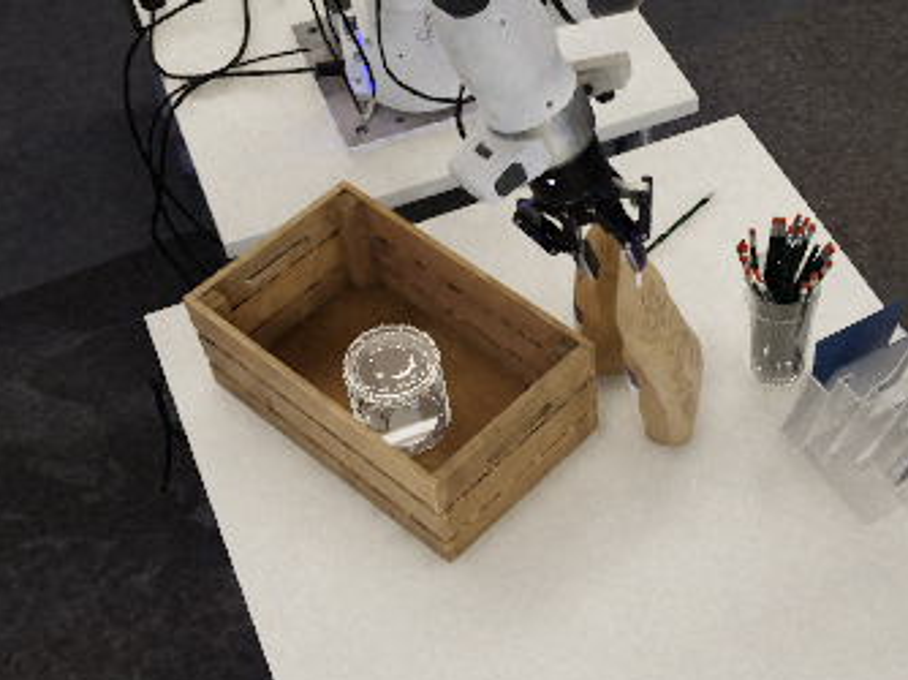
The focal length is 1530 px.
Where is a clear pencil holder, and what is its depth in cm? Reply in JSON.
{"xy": [778, 357], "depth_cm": 157.7}
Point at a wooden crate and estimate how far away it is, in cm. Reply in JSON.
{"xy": [333, 286], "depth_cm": 169.6}
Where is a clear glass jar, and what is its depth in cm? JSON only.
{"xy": [387, 374], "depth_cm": 150.4}
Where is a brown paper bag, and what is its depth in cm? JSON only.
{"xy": [645, 325], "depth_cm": 149.4}
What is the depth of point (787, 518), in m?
1.52
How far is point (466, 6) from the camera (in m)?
1.18
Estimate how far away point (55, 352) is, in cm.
262.3
